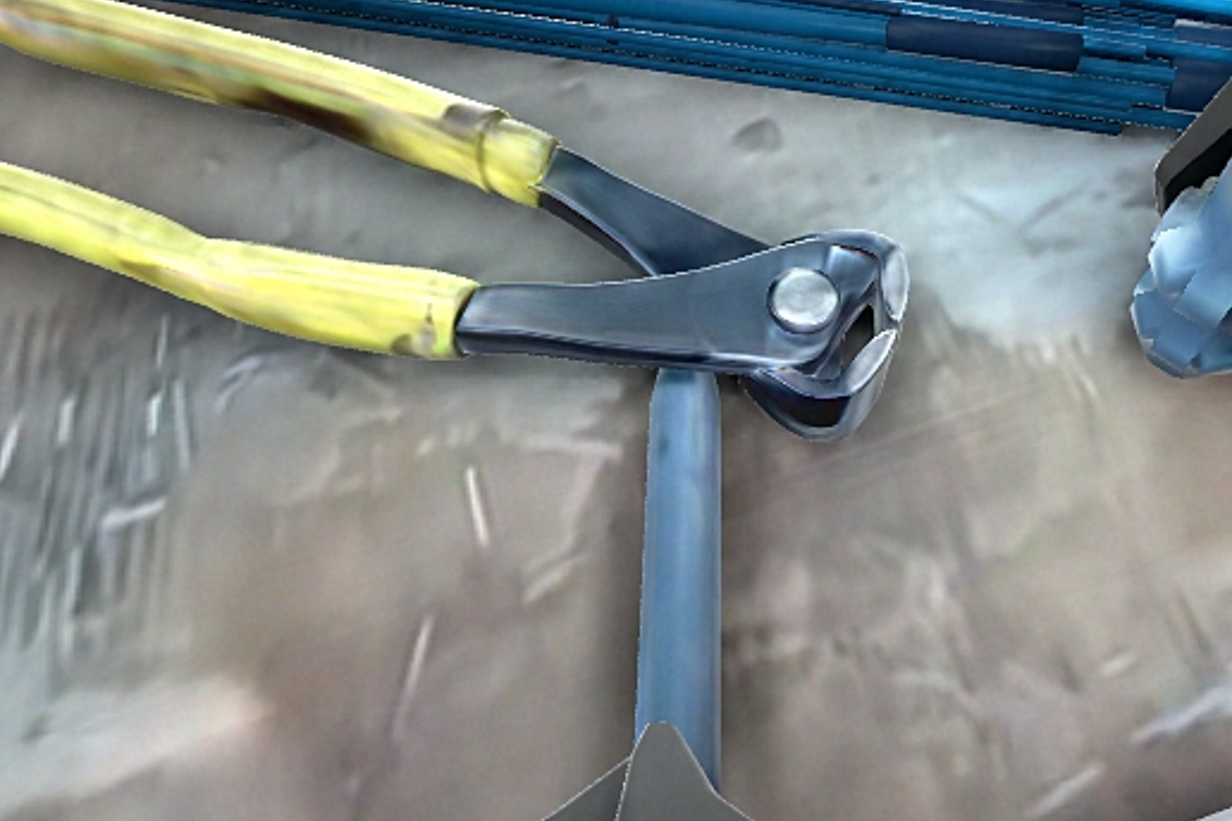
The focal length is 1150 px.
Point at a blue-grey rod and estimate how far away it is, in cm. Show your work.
Pixel: (664, 612)
Opposite edges: (642, 582), (721, 582)
Size in pixels = 721 - 642 = 79 px
Physical size ≈ 1.0 cm
Distance from the camera = focal length * physical size / size in pixels = 1150 * 1.0 / 79 = 14.6 cm
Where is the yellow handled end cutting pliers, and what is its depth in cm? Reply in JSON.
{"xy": [791, 344], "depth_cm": 16.2}
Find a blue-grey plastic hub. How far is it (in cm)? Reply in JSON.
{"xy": [1218, 254], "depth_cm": 14.9}
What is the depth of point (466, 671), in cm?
15.7
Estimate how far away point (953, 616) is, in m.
0.160
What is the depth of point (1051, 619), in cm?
16.0
